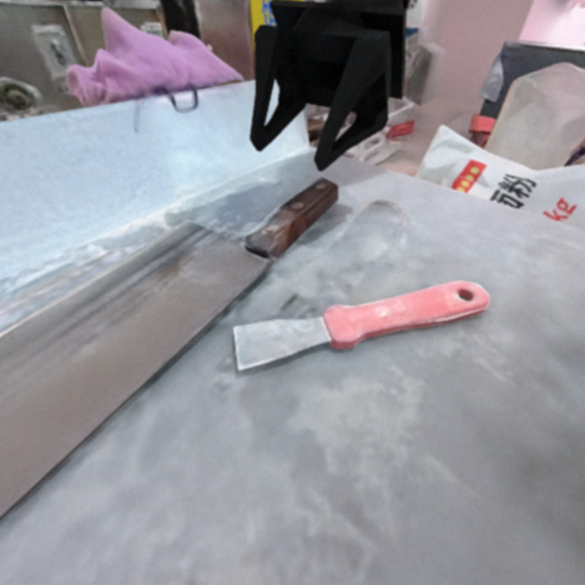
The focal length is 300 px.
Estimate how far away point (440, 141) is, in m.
1.25
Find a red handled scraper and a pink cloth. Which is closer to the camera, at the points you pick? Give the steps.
Red handled scraper: pixel (418, 309), depth ≈ 19.9 cm
Pink cloth: pixel (127, 54), depth ≈ 24.7 cm
Depths: 19.9 < 24.7
Closer to the camera: red handled scraper
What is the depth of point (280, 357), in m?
0.17
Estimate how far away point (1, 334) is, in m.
0.17
